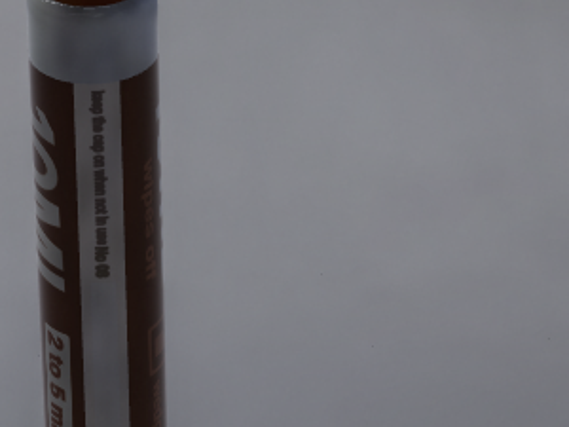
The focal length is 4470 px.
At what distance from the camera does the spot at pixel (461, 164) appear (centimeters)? 72.2 cm
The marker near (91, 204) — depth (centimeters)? 59.4 cm
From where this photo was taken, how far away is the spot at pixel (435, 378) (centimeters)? 67.1 cm
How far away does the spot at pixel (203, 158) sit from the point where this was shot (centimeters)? 72.4 cm
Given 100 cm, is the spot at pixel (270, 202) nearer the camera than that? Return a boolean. true
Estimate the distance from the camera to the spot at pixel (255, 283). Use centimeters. 69.3 cm
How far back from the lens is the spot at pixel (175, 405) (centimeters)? 66.6 cm
